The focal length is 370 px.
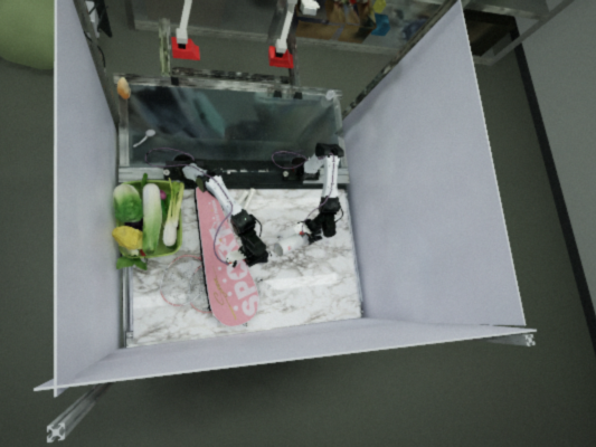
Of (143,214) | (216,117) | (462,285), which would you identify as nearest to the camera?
(462,285)

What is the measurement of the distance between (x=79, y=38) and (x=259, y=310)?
1.296 m

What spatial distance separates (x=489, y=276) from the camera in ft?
4.042

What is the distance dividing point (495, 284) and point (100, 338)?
4.271 feet

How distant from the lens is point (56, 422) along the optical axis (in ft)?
2.390

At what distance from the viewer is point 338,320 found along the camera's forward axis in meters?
1.912

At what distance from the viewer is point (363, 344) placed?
103.6 cm

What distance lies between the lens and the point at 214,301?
1697 mm

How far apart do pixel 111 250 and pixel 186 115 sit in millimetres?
807

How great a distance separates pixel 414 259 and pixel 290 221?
2.203 feet

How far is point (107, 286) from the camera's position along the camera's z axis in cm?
139.7

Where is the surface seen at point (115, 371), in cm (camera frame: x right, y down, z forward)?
(-43.3, 35.2, 87.1)

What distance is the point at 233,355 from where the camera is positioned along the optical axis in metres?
0.998

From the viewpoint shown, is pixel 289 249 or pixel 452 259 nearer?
pixel 452 259

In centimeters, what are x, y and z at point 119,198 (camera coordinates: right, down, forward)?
(-75.7, -10.6, 155.1)

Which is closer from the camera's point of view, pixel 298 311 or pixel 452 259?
pixel 452 259

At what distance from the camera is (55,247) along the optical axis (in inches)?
30.84
